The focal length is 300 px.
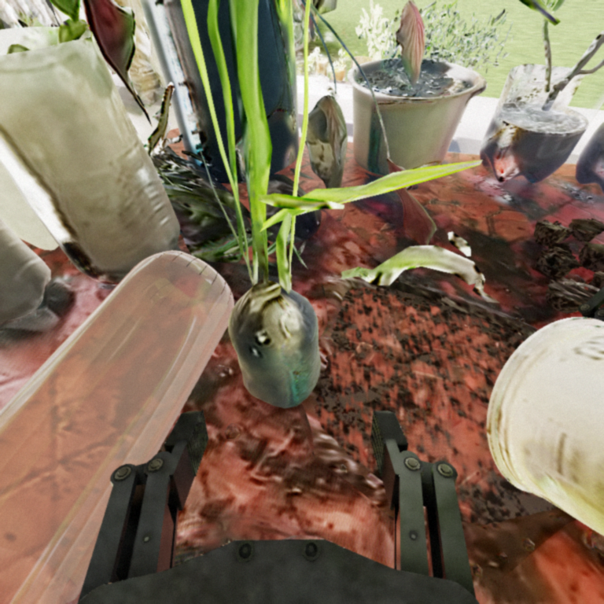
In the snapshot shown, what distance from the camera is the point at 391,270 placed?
0.587ft

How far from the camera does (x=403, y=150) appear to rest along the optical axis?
15.87 inches

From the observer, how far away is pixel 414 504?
3.54 inches

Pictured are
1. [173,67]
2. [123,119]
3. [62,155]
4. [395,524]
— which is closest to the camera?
[395,524]

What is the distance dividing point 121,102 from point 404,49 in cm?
32.0

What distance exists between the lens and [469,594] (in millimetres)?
68

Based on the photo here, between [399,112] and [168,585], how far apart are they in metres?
0.445

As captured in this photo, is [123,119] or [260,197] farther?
[123,119]

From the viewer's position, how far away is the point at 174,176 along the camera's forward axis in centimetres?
38.7

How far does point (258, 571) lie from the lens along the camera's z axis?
72 millimetres

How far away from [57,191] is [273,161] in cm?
27.9

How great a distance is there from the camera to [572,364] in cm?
13.7

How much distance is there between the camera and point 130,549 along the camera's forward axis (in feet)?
0.304

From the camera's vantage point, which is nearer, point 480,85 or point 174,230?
point 174,230

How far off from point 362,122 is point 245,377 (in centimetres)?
37.3

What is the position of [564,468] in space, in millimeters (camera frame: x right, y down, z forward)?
(112, 71, 129)

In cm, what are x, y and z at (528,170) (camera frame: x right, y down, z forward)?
(29.4, -17.1, 39.2)
